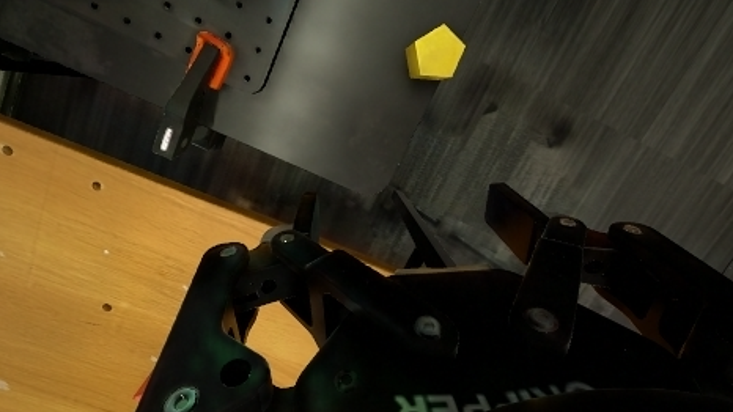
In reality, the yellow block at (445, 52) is 49 mm wide.
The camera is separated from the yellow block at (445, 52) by 242 mm.
